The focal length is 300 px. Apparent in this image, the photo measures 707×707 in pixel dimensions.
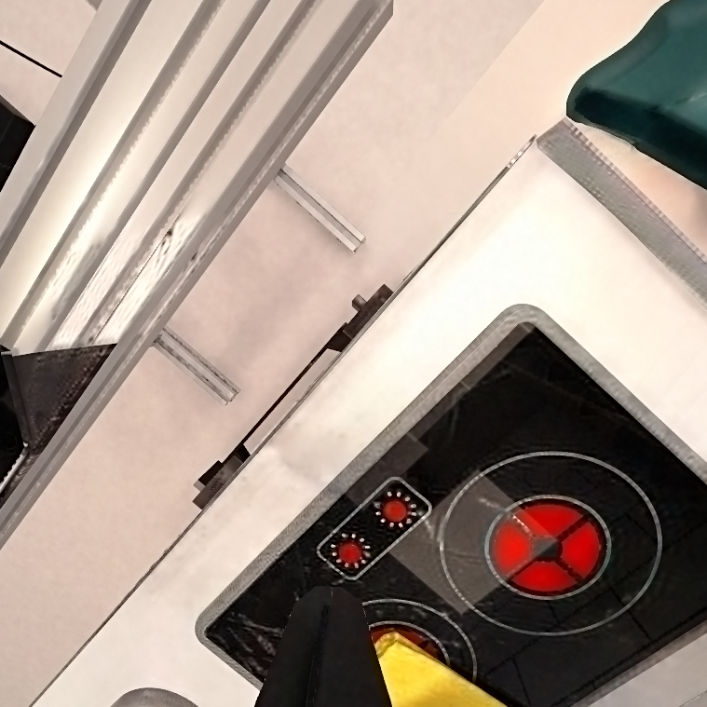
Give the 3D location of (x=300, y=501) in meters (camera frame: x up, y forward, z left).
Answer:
(-0.083, 0.170, 0.030)

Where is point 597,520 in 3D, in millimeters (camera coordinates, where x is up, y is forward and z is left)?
(-83, 151, -122)

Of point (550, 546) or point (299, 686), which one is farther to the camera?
point (550, 546)

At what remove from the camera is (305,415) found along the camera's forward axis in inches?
6.33

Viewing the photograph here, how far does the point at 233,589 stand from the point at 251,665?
5.6cm

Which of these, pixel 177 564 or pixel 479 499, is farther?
pixel 177 564

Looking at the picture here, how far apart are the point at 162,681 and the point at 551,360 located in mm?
317

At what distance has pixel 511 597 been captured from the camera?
0.536 ft

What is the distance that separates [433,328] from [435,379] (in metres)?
0.025

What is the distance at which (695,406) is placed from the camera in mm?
141

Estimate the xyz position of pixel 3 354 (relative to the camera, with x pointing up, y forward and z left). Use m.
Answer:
(0.000, 0.105, 0.122)

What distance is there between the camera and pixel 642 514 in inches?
5.85

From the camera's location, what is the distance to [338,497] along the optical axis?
16.3cm

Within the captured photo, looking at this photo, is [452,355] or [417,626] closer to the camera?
[452,355]

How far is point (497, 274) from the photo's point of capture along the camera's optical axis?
139 millimetres

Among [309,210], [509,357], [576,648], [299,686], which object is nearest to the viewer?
[299,686]

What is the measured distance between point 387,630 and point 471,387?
151mm

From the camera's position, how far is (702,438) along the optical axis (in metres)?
0.143

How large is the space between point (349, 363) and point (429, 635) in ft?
0.535

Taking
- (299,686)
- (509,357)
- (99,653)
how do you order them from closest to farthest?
(299,686), (509,357), (99,653)

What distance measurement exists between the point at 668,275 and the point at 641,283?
1.1cm

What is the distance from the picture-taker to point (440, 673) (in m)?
0.170

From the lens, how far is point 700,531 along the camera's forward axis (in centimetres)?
14.7
